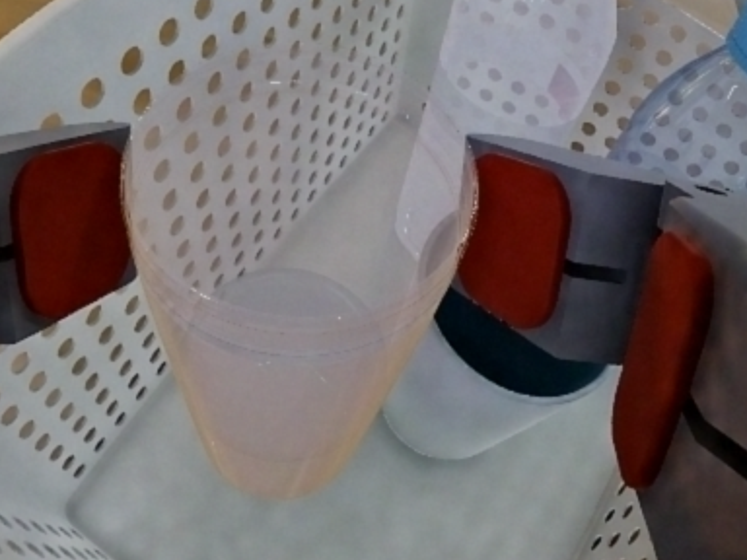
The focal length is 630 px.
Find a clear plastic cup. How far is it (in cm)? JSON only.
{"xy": [364, 195], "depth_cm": 16.6}
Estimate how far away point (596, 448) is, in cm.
30.0
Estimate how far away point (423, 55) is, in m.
0.339
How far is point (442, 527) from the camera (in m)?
0.283
